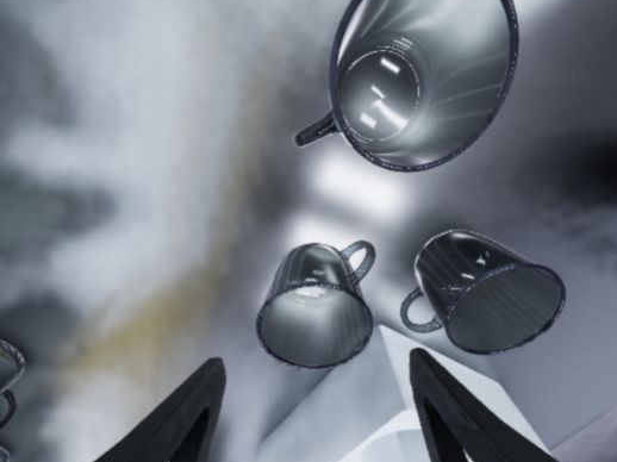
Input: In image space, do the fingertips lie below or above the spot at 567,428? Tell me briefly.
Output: The fingertips appear above the spot at 567,428 in the frame.
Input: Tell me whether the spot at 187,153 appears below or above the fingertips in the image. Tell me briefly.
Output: The spot at 187,153 appears above the fingertips in the image.
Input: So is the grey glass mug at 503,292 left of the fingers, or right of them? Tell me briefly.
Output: Should be right.
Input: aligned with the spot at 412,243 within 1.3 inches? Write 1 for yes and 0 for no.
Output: 0
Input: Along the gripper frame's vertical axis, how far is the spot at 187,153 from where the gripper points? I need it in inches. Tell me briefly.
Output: Go 3.0 inches up.
